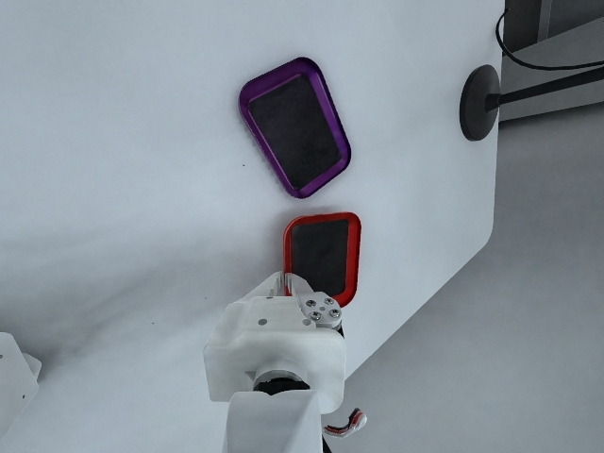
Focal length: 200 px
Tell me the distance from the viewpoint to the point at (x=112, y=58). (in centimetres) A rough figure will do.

13 cm.

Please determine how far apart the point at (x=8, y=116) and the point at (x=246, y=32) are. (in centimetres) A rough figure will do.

16 cm.

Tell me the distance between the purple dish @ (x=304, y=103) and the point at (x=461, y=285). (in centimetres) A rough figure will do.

51 cm.

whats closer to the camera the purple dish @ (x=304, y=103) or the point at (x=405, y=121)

The purple dish @ (x=304, y=103).

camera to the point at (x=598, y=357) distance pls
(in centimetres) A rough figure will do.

28 cm.

